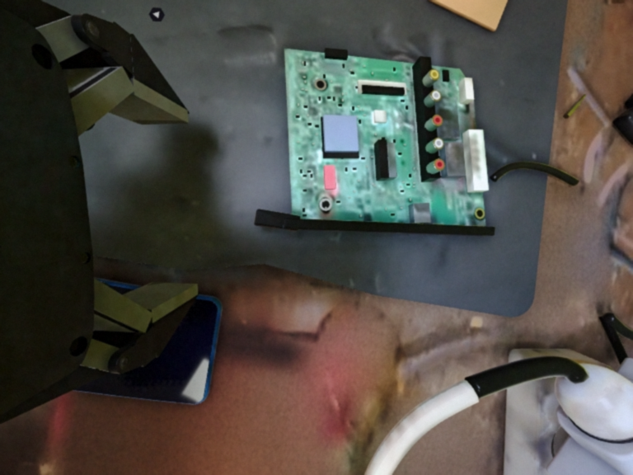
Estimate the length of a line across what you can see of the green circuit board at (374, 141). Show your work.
Physical size ≈ 14.6 cm
Opposite edges: (288, 139), (484, 144)
Size in pixels = √((484 − 288)² + (144 − 139)²) = 196 px
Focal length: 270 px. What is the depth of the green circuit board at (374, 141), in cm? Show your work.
Depth = focal length × physical size / size in pixels = 270 × 14.6 / 196 = 20.1 cm
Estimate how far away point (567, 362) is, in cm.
14.9
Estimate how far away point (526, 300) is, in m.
0.218
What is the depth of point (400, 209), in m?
0.193
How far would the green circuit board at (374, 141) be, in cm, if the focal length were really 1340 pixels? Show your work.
Depth = focal length × physical size / size in pixels = 1340 × 14.6 / 196 = 99.8 cm
